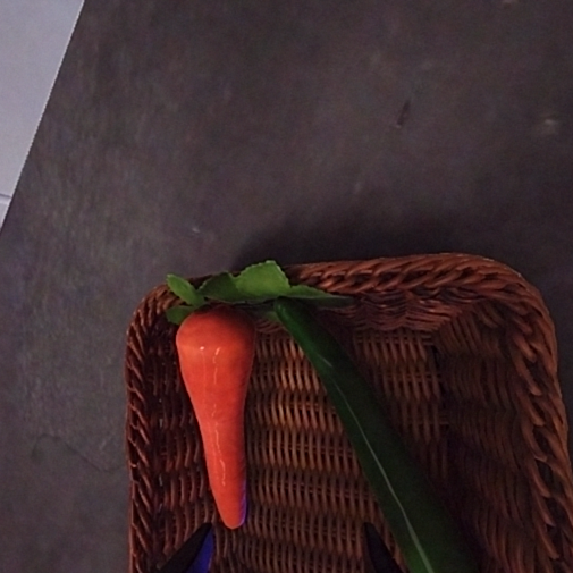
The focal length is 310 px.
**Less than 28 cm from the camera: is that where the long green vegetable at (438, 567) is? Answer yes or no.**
Yes

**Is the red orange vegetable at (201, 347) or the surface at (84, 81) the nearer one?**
The red orange vegetable at (201, 347)

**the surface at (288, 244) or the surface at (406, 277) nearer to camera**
The surface at (406, 277)

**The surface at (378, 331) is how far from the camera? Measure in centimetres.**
17.0 cm

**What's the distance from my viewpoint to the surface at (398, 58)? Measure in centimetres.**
18.3 cm

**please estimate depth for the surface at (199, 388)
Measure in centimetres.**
15.5 cm

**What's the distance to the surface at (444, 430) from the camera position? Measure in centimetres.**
15.5 cm

